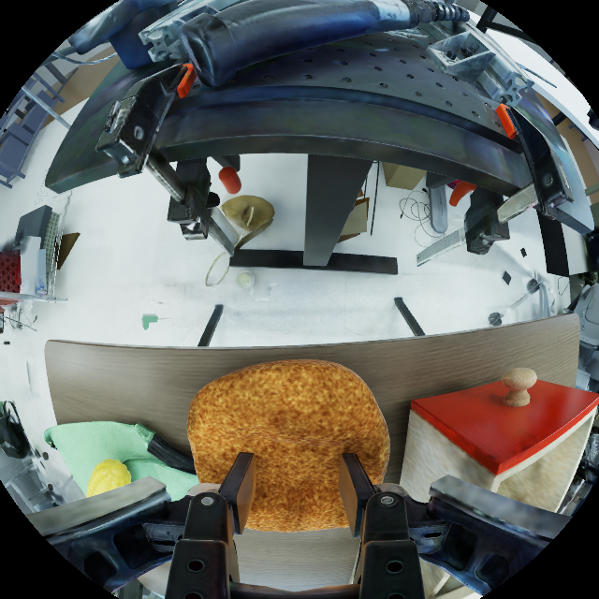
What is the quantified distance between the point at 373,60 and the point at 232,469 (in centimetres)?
26.6

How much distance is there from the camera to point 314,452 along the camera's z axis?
3.78 inches

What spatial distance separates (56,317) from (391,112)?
162.4 cm

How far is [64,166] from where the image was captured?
11.8 cm

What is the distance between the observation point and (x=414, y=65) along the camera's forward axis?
0.369ft

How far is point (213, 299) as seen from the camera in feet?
2.811

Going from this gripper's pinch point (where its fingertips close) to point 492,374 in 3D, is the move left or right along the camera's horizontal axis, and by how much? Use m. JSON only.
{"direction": "right", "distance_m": 0.162}

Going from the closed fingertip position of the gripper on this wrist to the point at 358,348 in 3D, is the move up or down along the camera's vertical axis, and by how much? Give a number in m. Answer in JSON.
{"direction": "up", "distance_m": 0.048}

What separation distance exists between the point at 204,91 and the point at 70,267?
1404 millimetres

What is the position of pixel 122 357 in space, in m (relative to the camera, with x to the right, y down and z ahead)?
(-0.140, 0.046, 0.150)

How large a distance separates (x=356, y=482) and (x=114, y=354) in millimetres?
189

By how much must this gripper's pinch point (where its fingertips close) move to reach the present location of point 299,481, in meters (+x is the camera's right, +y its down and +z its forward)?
(0.001, 0.013, 0.004)

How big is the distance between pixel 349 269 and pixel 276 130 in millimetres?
717

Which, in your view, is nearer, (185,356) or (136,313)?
(185,356)

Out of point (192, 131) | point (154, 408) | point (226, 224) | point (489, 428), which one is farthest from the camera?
point (226, 224)

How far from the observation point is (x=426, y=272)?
0.857 m

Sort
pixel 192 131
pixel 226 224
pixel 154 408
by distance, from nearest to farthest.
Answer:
pixel 192 131 → pixel 154 408 → pixel 226 224

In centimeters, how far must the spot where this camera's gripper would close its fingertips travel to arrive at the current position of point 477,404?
11.1

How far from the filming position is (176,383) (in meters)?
0.149

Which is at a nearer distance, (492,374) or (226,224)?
(492,374)

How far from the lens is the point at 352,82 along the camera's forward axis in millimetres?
109

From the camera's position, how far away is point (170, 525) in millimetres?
41

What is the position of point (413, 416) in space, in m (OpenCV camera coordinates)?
(0.074, 0.076, 0.133)

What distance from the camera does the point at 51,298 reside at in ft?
2.410

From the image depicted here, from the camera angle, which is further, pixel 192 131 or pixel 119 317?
pixel 119 317

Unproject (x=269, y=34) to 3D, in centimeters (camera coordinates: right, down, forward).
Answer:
(-1.7, -14.6, 7.3)

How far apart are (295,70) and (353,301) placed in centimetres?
78.4
